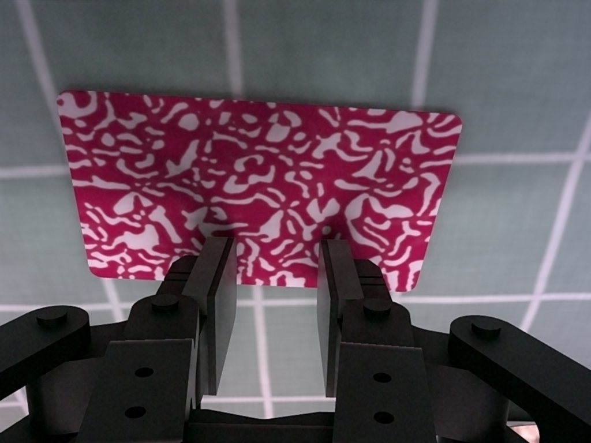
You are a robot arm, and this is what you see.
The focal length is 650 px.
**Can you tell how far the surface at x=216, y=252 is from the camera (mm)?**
146 mm

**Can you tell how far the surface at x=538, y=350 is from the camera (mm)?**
105 mm

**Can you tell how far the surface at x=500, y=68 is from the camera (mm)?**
132 mm

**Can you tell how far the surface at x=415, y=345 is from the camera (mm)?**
116 mm

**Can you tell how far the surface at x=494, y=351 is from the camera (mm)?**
105 mm

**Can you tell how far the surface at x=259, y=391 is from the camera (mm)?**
208 mm

